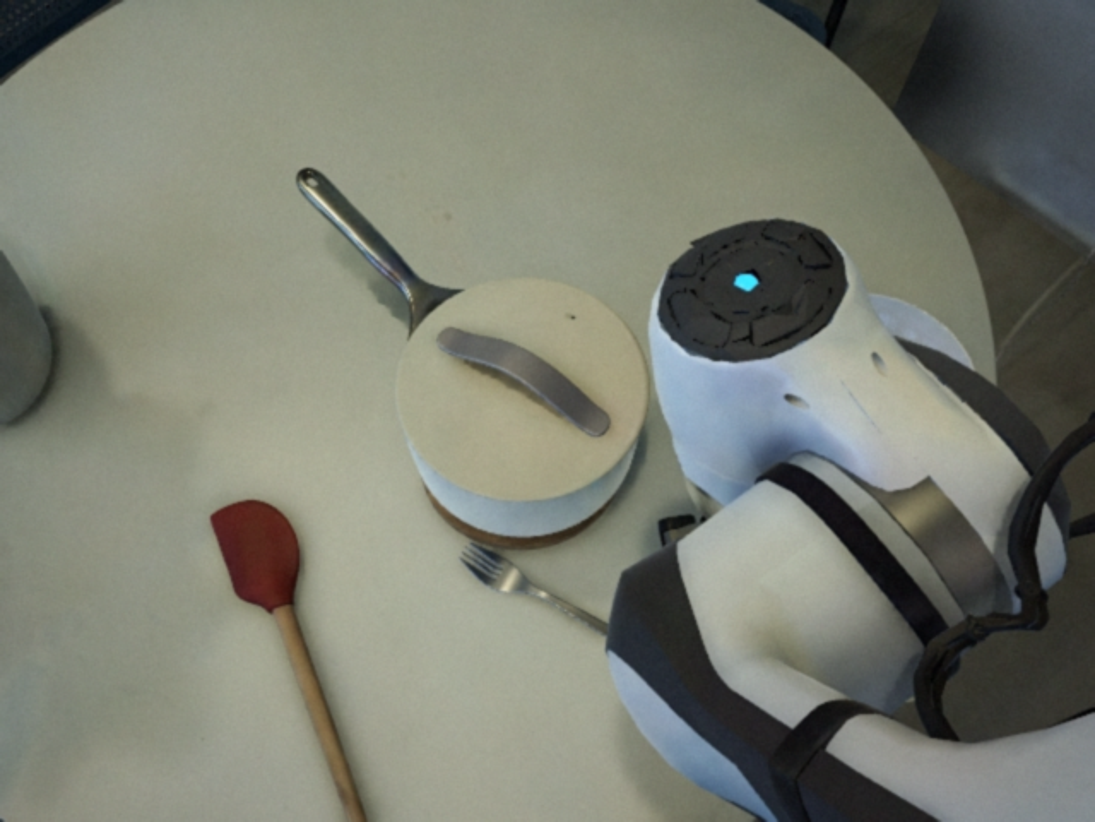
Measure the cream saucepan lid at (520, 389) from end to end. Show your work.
True span ≈ 20.0 cm
Edge pixels: (395, 389), (649, 389)
Span in the image = 649 − 395 = 254 px
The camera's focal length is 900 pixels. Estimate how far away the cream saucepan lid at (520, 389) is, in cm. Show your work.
Depth = focal length × true span ÷ span in the image = 900 × 20.0 ÷ 254 = 70.9 cm
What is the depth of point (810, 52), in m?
1.05
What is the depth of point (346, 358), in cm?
86.0
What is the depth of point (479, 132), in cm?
99.2
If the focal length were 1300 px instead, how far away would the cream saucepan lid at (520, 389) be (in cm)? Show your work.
Depth = focal length × true span ÷ span in the image = 1300 × 20.0 ÷ 254 = 102.4 cm
